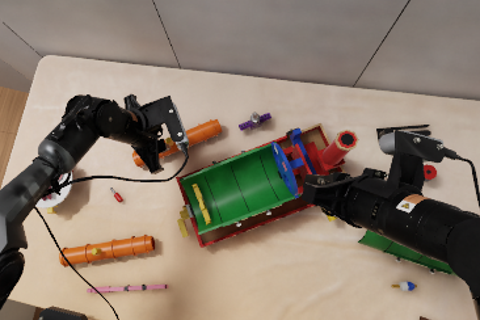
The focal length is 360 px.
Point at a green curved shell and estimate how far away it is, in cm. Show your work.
Pixel: (223, 192)
Endpoints: (189, 207), (280, 173)
Span in pixels = √((280 - 189)² + (207 - 173)²) = 97 px
True span ≈ 19.6 cm
Distance = focal length × true span / span in pixels = 360 × 19.6 / 97 = 72.7 cm
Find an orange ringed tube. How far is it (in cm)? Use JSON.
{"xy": [92, 253], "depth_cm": 75.1}
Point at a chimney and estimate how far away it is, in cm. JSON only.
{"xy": [349, 140], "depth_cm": 60.4}
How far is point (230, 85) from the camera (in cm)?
85.1
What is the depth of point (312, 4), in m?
0.574
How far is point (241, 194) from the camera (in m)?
0.727
